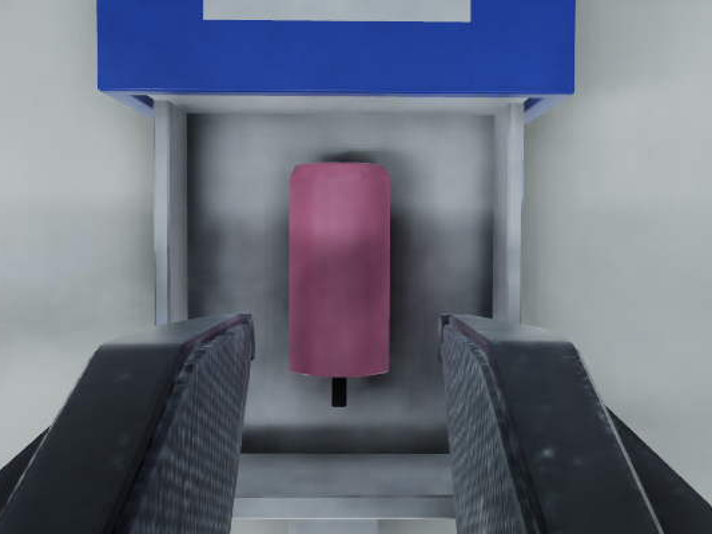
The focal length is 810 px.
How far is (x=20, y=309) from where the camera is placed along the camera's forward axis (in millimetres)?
124

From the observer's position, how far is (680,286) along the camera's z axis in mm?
123

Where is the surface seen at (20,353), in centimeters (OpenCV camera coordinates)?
(-5.1, 1.3, 12.4)

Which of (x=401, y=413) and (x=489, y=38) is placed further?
(x=401, y=413)

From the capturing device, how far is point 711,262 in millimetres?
123

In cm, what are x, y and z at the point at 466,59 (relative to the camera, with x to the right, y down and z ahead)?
(1.3, -2.3, 9.1)

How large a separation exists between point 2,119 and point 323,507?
0.249 feet

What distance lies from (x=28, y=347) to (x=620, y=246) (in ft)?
0.302

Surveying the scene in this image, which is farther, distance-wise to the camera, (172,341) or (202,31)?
(202,31)

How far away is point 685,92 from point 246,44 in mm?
70

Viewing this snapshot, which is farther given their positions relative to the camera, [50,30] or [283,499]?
[50,30]

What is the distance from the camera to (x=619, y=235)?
0.123 m

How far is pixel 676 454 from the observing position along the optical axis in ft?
0.409

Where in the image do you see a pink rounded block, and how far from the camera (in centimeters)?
(338, 345), 10.1 centimeters

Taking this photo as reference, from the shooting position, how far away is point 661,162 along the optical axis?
123mm

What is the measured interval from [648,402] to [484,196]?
43 mm

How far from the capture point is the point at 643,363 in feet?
0.407

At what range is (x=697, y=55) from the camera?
0.122m
